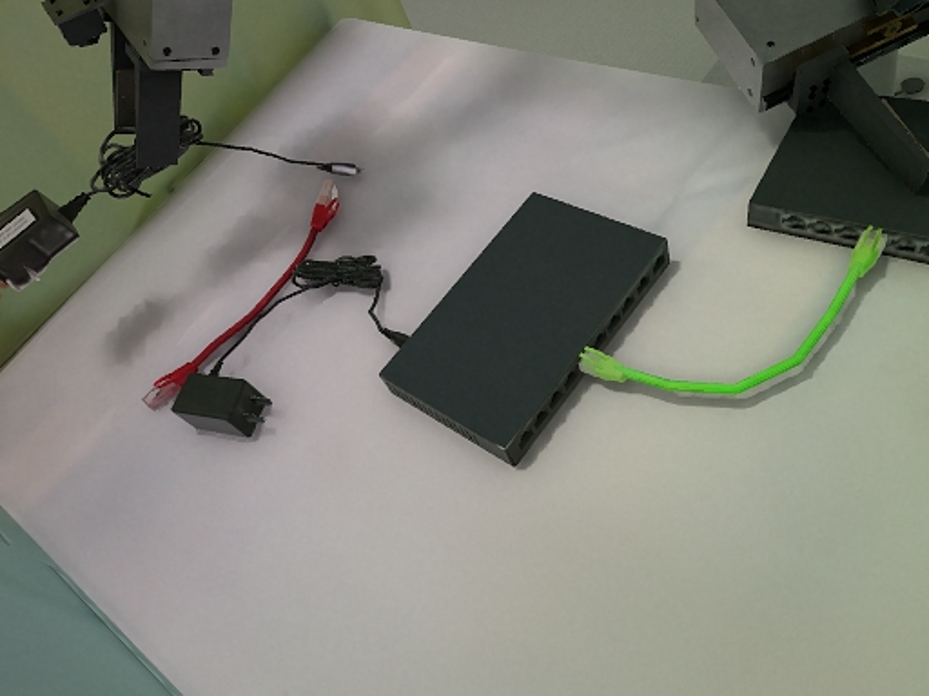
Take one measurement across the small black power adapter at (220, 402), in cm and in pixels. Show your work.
Real size ≈ 5.6 cm
Edges: (185, 379), (255, 426)
Size in pixels = √((255 - 185)² + (426 - 379)²) = 84 px
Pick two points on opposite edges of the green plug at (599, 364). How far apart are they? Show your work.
Real size ≈ 2.4 cm
Edges: (582, 357), (623, 374)
Size in pixels = √((623 - 582)² + (374 - 357)²) = 44 px
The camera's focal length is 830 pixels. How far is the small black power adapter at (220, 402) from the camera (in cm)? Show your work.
Distance from the camera = focal length · real size / size in pixels = 830 · 5.6 / 84 = 55.3 cm
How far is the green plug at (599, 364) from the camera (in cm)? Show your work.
Distance from the camera = focal length · real size / size in pixels = 830 · 2.4 / 44 = 45.3 cm
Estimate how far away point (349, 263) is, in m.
0.57
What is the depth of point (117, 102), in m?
0.55
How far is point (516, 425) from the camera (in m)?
0.44
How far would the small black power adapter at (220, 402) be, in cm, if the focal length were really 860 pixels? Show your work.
Distance from the camera = focal length · real size / size in pixels = 860 · 5.6 / 84 = 57.3 cm
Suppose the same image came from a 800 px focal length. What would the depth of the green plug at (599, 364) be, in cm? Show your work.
Distance from the camera = focal length · real size / size in pixels = 800 · 2.4 / 44 = 43.6 cm
